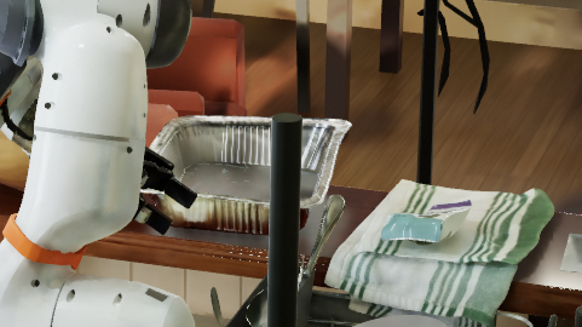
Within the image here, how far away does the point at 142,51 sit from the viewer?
237.8cm

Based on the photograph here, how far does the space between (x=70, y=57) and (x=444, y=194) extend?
3.690 feet

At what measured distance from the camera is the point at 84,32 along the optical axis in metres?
2.355

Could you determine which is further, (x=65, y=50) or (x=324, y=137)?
(x=324, y=137)

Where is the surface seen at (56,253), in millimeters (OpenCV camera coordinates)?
(-227, 87, 2353)

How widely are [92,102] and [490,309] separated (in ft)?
2.981

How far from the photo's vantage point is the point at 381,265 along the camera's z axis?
3159mm

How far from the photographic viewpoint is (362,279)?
3157 millimetres

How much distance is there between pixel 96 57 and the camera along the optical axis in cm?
234.0

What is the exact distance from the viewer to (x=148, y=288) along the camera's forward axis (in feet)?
7.743

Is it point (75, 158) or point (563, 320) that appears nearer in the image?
point (75, 158)

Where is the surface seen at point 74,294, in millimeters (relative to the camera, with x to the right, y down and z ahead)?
(-210, 127, 2362)

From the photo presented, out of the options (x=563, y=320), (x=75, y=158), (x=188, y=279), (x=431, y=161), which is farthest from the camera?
(x=431, y=161)

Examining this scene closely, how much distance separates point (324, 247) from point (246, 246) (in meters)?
0.104

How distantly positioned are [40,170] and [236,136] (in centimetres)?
115.5

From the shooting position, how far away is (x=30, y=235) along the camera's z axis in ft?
7.704

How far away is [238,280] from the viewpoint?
3.428 m
